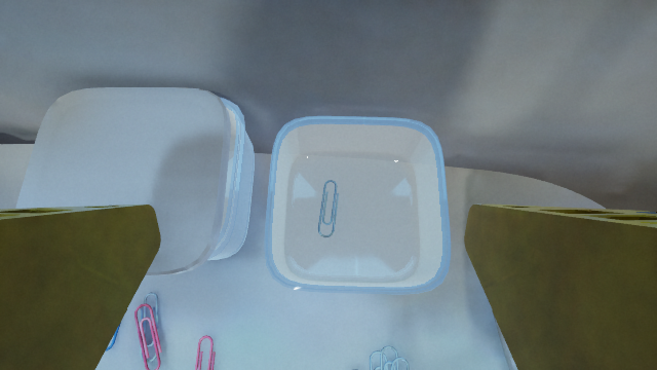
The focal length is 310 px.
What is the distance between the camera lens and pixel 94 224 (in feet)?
0.233

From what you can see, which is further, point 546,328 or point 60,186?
point 60,186

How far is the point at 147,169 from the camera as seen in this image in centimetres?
12.6

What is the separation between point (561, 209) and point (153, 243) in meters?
0.110

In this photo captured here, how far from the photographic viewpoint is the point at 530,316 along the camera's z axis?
0.067 meters

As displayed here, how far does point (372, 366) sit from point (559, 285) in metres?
0.111

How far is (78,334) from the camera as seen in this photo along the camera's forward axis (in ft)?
0.221

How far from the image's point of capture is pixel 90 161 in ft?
0.417

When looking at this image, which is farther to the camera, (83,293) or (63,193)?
(63,193)

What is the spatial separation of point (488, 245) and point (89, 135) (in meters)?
0.155

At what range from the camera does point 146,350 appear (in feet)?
0.474

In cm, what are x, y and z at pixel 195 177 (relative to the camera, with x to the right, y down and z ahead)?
(-5.4, -0.3, 12.5)

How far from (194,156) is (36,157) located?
0.064 m

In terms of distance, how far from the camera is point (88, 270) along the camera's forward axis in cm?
7.0

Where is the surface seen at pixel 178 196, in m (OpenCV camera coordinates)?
(-0.060, 0.005, 0.123)

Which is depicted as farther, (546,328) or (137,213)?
(137,213)

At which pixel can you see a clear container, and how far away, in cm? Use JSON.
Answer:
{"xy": [388, 185], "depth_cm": 17.0}

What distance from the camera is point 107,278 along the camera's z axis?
0.075 m
